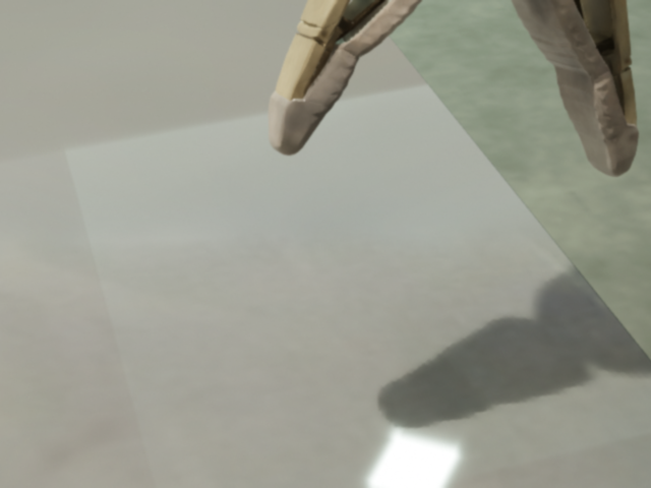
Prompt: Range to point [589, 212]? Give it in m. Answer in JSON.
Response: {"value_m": 2.387}

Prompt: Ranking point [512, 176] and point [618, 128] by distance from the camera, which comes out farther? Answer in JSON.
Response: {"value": "point [512, 176]"}

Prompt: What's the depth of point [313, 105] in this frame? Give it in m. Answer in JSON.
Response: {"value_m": 0.531}

